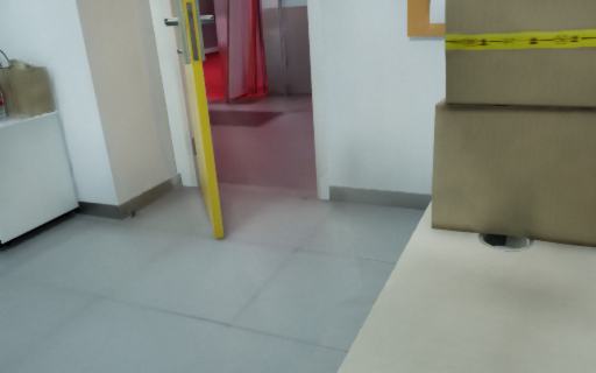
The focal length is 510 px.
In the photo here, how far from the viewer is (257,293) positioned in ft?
6.540

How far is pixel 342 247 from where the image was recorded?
229.7 cm

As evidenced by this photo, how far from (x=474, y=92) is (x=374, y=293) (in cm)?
138.8

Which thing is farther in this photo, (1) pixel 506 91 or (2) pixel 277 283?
(2) pixel 277 283

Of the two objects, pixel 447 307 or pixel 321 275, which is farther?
pixel 321 275

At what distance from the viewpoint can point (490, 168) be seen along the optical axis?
679 millimetres

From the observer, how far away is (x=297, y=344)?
5.521 ft

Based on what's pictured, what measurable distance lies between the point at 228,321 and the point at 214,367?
0.801 feet

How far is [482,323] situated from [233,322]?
1.404 metres

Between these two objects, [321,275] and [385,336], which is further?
[321,275]

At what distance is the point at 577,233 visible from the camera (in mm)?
659

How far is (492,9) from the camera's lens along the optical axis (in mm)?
609

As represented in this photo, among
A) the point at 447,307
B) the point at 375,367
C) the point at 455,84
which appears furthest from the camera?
the point at 455,84

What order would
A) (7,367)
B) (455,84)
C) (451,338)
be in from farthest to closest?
(7,367) → (455,84) → (451,338)

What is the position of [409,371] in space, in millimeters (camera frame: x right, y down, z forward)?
(102, 169, 470)

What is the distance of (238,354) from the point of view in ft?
5.429

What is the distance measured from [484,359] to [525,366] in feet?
0.114

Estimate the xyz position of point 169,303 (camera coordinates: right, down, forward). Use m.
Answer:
(-0.493, 0.448, 1.969)

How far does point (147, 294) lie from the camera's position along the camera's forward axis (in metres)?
2.044

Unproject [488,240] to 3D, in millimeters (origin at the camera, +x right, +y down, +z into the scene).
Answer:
(268, 76, 724)

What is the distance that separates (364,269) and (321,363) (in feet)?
1.924

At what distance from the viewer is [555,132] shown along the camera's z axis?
0.631m

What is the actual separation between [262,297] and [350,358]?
1502 mm
